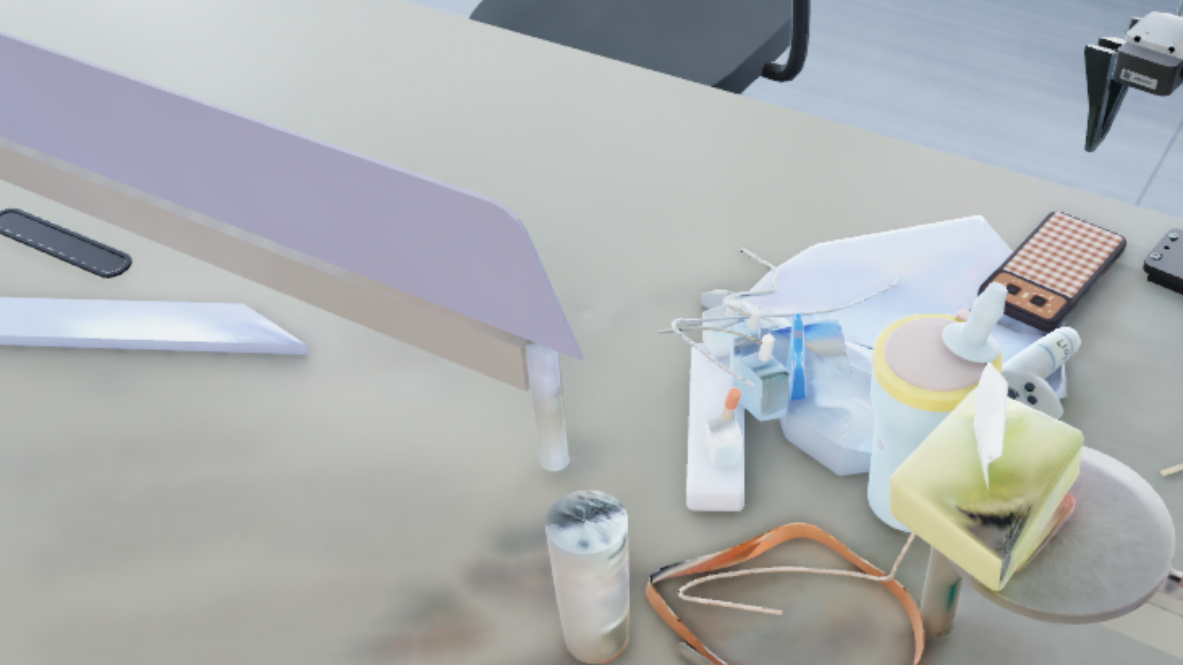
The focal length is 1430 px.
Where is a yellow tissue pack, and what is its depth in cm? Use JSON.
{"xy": [957, 494], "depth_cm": 98.2}
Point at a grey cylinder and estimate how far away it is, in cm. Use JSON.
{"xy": [596, 549], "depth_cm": 105.4}
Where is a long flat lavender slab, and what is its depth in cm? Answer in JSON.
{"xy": [241, 321], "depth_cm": 146.6}
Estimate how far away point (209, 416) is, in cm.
139.4
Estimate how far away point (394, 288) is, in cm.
127.7
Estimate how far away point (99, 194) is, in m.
1.43
